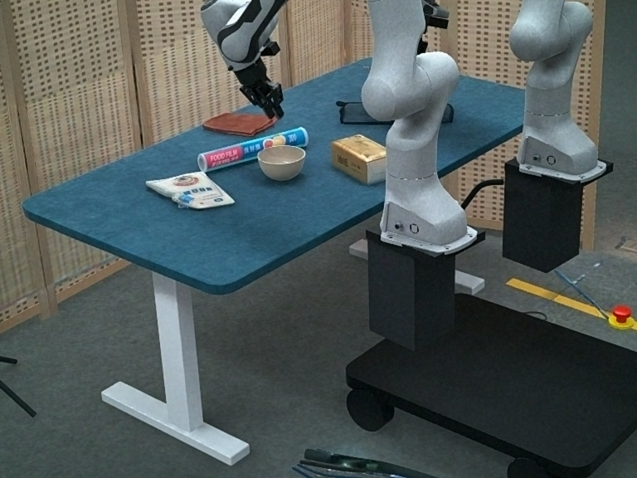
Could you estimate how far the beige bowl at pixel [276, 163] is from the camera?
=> 3.00 m.
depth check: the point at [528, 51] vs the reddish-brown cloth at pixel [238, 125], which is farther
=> The reddish-brown cloth at pixel [238, 125].
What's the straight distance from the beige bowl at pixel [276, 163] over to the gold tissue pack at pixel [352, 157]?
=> 0.19 m.
